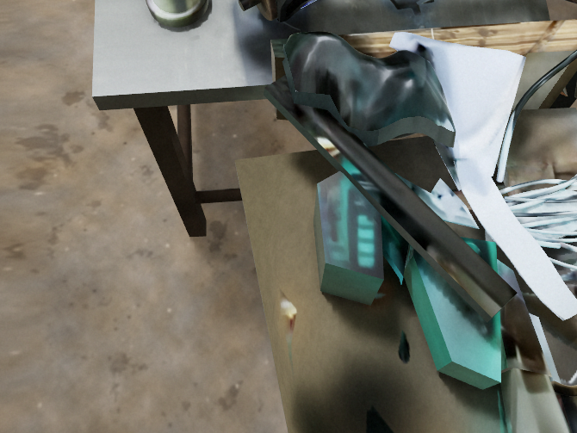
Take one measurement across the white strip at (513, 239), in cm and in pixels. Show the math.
Actual span ≈ 19.9 cm
Edge pixels: (455, 158), (569, 317)
Span in pixels = √((569 − 455)² + (317 − 158)²) = 196 px
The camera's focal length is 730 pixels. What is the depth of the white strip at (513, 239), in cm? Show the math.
Depth = focal length × actual span ÷ span in pixels = 730 × 19.9 ÷ 196 = 74.1 cm
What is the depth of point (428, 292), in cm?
72.1
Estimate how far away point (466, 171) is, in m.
0.78
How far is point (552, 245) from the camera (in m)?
0.79
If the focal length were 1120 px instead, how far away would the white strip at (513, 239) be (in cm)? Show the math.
Depth = focal length × actual span ÷ span in pixels = 1120 × 19.9 ÷ 196 = 113.7 cm
